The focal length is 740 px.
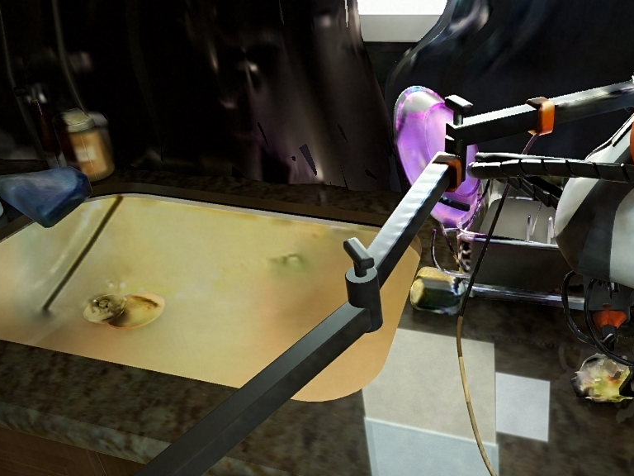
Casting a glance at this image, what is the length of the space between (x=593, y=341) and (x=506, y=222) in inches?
19.54

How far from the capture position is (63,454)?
37.89 inches

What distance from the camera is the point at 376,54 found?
1158mm

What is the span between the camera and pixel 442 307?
37.00 inches

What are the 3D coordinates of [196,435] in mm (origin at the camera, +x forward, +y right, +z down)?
(451, -73, 119)

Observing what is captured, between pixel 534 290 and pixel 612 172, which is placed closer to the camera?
pixel 612 172

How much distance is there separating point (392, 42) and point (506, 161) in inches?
27.51

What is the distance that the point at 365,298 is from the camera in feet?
1.733

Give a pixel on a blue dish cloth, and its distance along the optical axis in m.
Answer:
[63, 195], 1.322 m

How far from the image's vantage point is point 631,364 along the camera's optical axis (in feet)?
1.853

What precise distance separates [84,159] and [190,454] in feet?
3.535

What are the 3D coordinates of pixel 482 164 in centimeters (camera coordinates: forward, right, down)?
(50.4, 11.4, -5.1)

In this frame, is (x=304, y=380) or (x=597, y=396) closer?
(x=304, y=380)

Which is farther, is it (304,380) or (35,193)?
(35,193)

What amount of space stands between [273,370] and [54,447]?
0.591 m

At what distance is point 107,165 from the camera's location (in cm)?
144.8

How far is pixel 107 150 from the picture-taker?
1445 mm

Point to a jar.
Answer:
(95, 155)

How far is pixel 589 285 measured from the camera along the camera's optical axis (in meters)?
0.554
